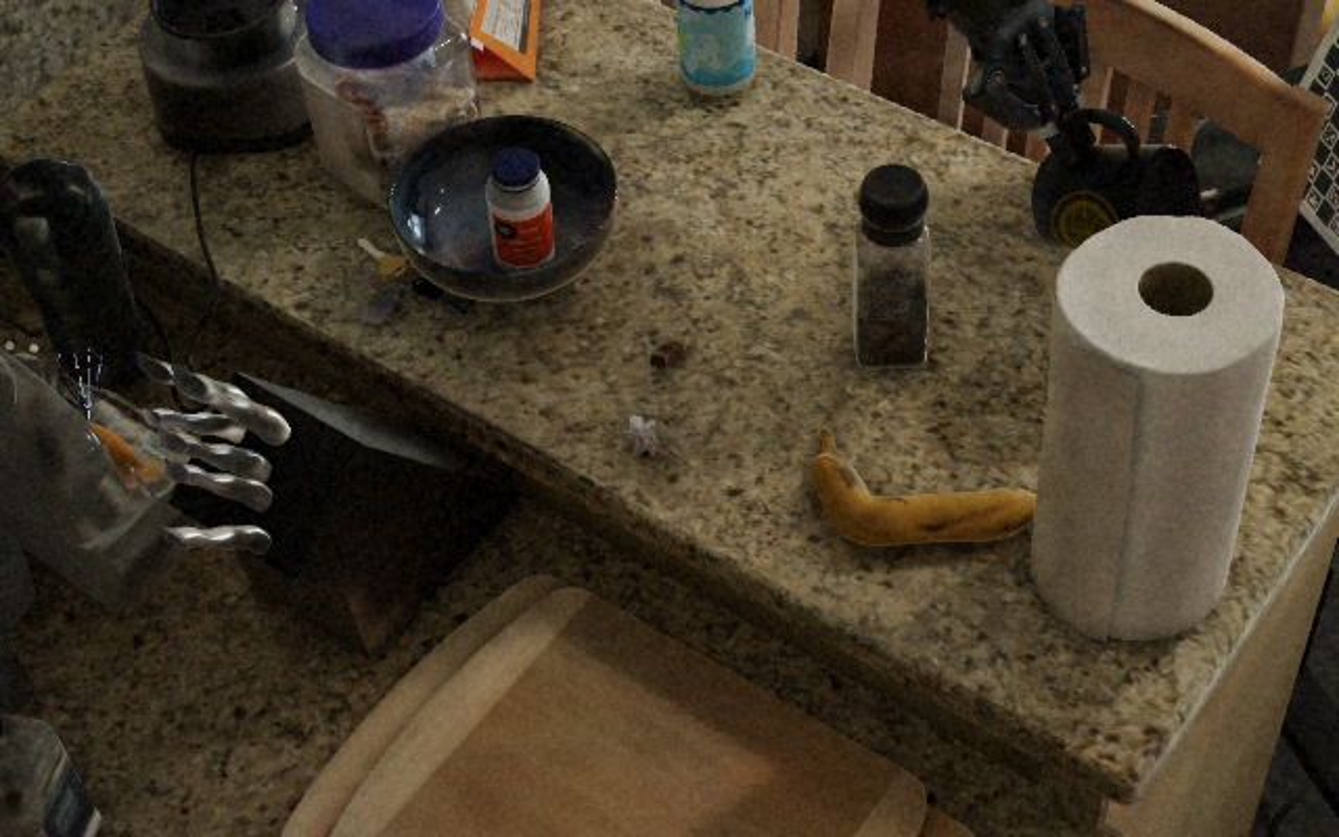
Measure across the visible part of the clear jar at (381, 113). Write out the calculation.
Physical size: about 14.5 cm
Opposite edges: (312, 126), (478, 97)
Apparent size = sqrt((478 - 312)^2 + (126 - 97)^2) = 169 px
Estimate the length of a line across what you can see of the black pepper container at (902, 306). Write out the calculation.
Physical size: about 5.8 cm
Opposite edges: (853, 291), (930, 293)
Apparent size = sqrt((930 - 853)^2 + (293 - 291)^2) = 77 px
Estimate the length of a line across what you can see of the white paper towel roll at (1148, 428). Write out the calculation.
Physical size: about 13.5 cm
Opposite edges: (1044, 419), (1257, 438)
Apparent size = sqrt((1257 - 1044)^2 + (438 - 419)^2) = 214 px
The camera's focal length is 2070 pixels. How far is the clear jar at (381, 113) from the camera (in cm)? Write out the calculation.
Distance from the camera = focal length * physical size / apparent size = 2070 * 14.5 / 169 = 177.6 cm
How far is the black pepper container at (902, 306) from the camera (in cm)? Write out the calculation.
Distance from the camera = focal length * physical size / apparent size = 2070 * 5.8 / 77 = 155.9 cm
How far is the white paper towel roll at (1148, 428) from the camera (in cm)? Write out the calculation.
Distance from the camera = focal length * physical size / apparent size = 2070 * 13.5 / 214 = 130.6 cm
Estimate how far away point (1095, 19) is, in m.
1.82
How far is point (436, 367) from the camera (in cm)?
166.4
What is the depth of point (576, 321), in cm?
168.7
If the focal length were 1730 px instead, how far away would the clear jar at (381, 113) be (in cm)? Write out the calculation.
Distance from the camera = focal length * physical size / apparent size = 1730 * 14.5 / 169 = 148.4 cm
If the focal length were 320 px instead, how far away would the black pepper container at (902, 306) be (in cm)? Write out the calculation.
Distance from the camera = focal length * physical size / apparent size = 320 * 5.8 / 77 = 24.1 cm
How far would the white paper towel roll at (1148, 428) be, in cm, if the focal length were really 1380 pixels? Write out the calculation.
Distance from the camera = focal length * physical size / apparent size = 1380 * 13.5 / 214 = 87.1 cm
